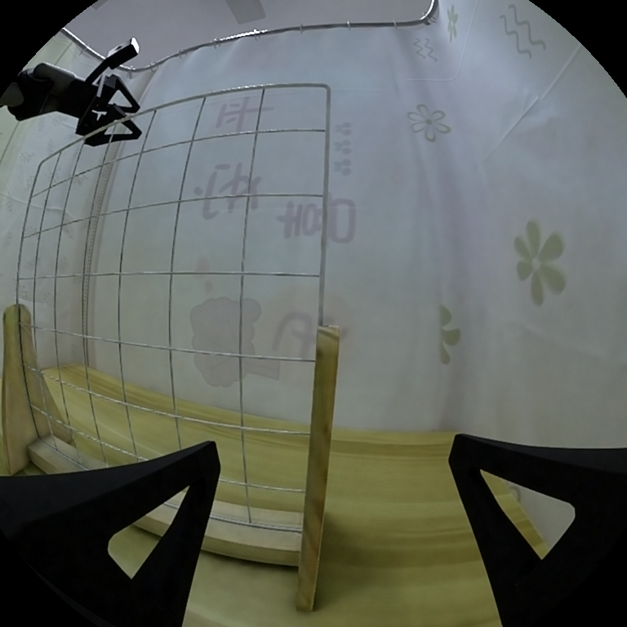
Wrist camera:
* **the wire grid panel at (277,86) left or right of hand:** left
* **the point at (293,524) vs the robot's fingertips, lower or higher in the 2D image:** lower
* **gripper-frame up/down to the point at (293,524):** down: 13.6 cm
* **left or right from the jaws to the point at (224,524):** left
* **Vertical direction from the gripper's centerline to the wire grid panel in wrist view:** up
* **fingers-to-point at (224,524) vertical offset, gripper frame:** down: 13.2 cm
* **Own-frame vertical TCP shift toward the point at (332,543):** down
